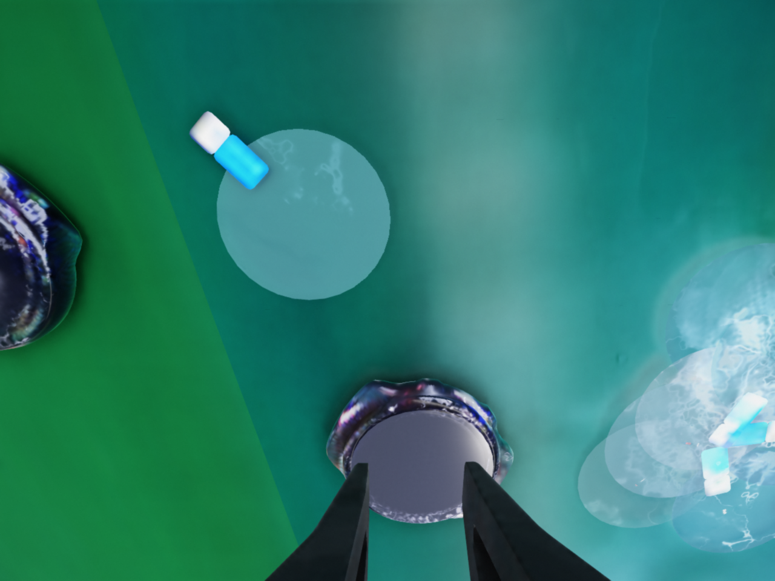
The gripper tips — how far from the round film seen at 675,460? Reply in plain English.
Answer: Straight-line range from the fingertips to the round film seen at 675,460: 0.086 m.
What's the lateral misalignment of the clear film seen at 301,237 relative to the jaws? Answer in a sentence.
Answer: Taken left-right from the claw, the clear film seen at 301,237 is located 0.029 m to the left.
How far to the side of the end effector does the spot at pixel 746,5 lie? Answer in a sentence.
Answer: To be in line with the spot at pixel 746,5, the fingertips should slide 0.073 m to the right.
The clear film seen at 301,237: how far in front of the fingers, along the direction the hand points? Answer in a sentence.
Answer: The forward distance from the fingertips along the approach axis to the clear film seen at 301,237 is 0.025 m.
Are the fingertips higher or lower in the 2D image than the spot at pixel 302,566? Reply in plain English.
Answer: In the 2D image, the fingertips appear higher than the spot at pixel 302,566.
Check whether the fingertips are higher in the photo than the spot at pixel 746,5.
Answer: No.
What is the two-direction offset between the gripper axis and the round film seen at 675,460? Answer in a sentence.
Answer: In gripper coordinates, pointing the fingers straight at the round film seen at 675,460 calls for a shift of 0.082 m to the right and 0.014 m down.
